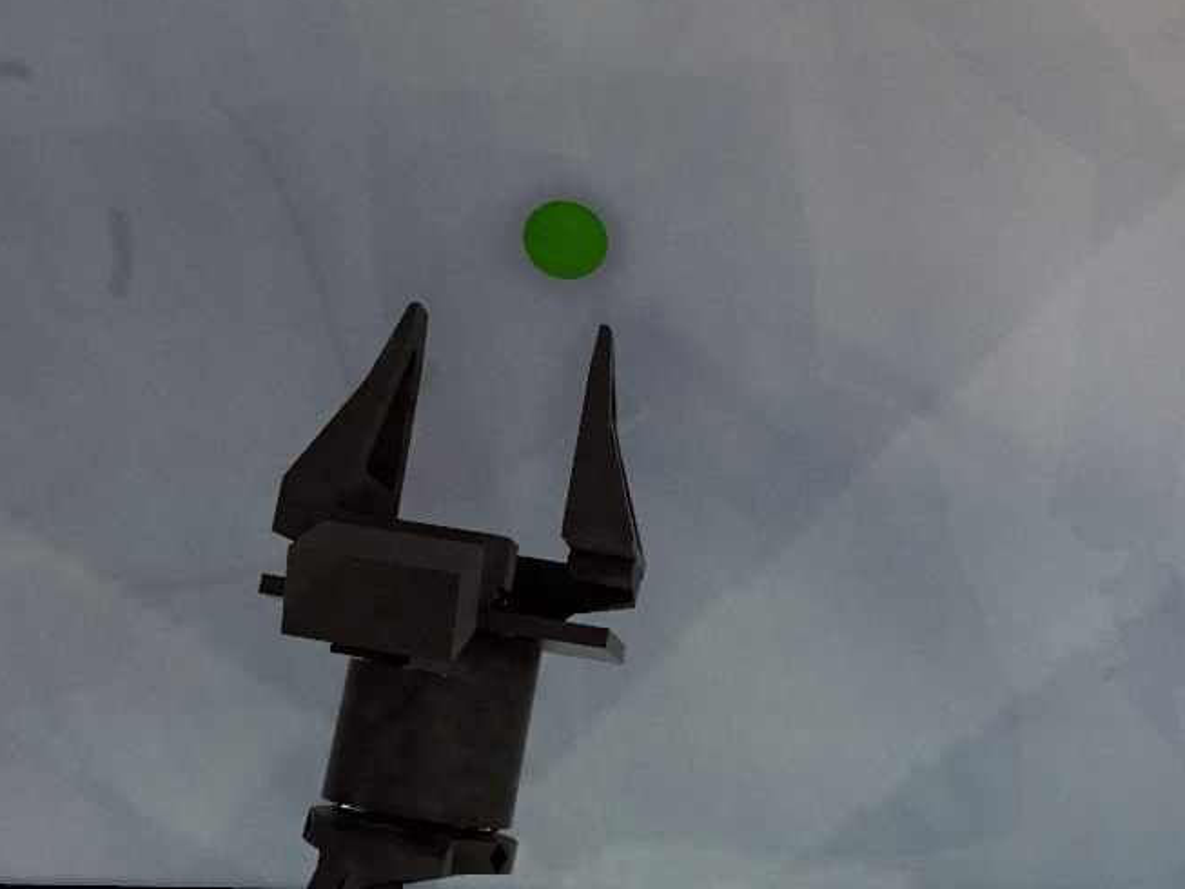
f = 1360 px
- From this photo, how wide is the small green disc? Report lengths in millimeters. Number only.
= 30
